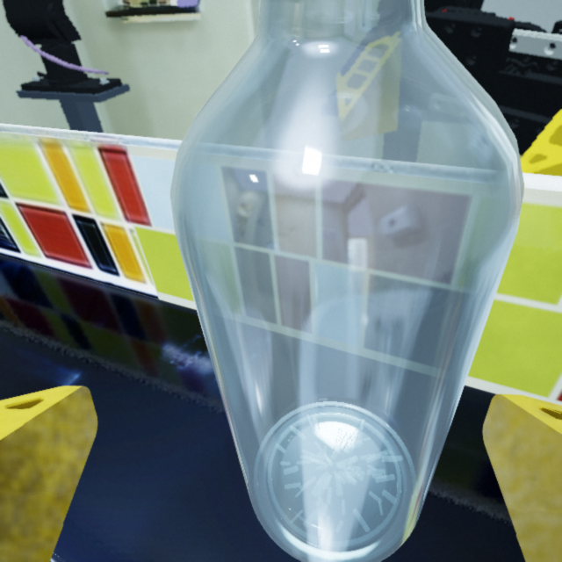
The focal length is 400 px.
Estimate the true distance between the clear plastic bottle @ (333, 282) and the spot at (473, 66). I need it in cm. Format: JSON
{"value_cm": 9.0}
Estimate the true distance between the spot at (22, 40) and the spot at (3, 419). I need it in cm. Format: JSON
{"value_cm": 16.5}
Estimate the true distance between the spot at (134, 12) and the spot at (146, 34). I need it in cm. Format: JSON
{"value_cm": 0.7}
